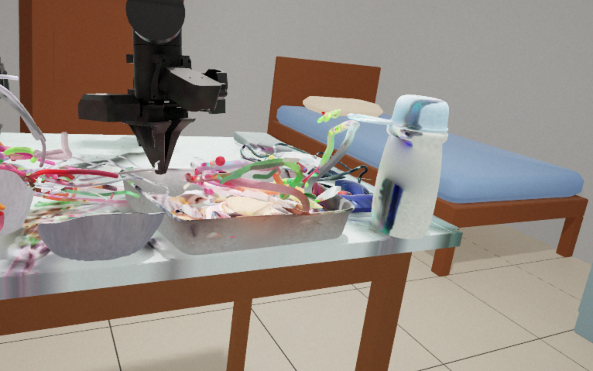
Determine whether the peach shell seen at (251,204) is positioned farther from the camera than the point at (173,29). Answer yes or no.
Yes.
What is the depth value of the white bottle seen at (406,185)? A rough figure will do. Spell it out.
Sixty-one centimetres.
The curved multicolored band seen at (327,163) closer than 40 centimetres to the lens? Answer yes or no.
No.
